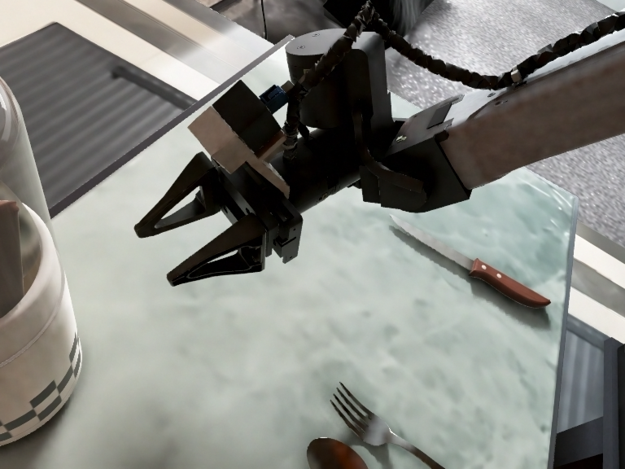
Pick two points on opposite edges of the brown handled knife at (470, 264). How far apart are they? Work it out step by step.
True span ~ 20.1 cm
Opposite edges: (393, 220), (543, 307)
Span in pixels = sqrt((543 - 393)**2 + (307 - 220)**2) = 173 px
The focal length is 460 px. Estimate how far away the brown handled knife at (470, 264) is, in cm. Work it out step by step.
Distance from the camera = focal length * true span / span in pixels = 460 * 20.1 / 173 = 53.4 cm
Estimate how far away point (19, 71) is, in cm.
95.0
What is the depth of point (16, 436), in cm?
30.6
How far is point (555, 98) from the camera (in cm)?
28.2
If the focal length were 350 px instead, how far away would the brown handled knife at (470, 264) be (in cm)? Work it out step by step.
Distance from the camera = focal length * true span / span in pixels = 350 * 20.1 / 173 = 40.7 cm
